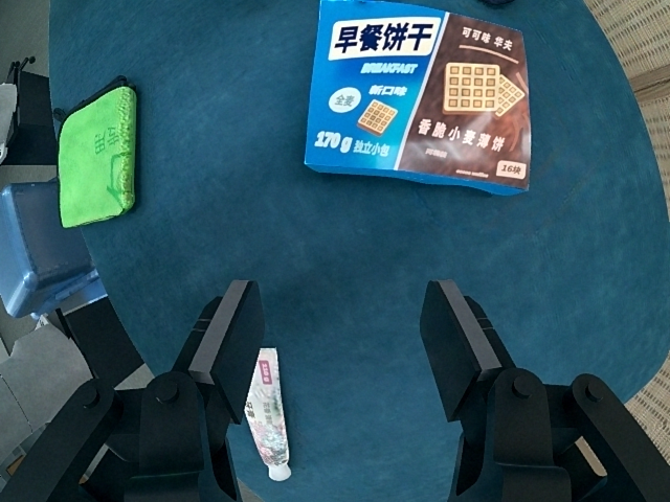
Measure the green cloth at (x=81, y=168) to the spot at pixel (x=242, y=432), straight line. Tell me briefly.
About 36.5 centimeters, straight-line.
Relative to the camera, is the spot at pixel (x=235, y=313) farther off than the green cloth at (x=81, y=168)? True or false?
False.
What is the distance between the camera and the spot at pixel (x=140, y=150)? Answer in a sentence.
That's 24.7 centimeters.
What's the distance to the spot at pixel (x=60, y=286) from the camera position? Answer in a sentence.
It's roughly 36.8 centimeters from the lens.
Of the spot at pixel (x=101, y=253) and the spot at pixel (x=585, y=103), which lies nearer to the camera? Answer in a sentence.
The nearer one is the spot at pixel (x=585, y=103).
